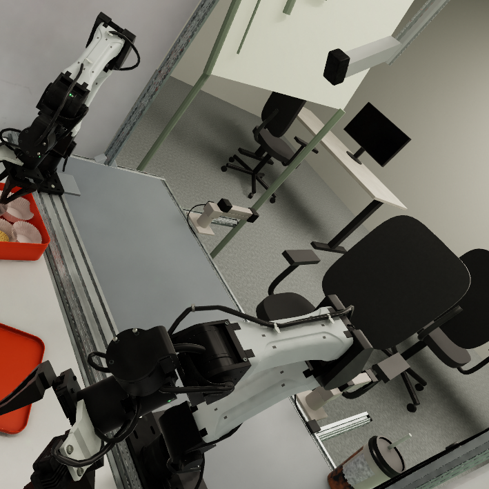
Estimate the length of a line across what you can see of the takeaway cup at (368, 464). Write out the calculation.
True span ≈ 18.0 cm
Endpoints: (328, 486), (397, 449)
Span in pixels = √((397 - 328)² + (486 - 449)²) = 78 px
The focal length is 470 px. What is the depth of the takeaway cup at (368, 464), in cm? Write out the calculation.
Depth = focal length × true span / span in pixels = 470 × 18.0 / 78 = 108.5 cm
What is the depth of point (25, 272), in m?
0.986
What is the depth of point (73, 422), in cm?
51.8
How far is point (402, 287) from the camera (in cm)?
208.2
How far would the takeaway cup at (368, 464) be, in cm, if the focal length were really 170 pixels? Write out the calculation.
Depth = focal length × true span / span in pixels = 170 × 18.0 / 78 = 39.2 cm
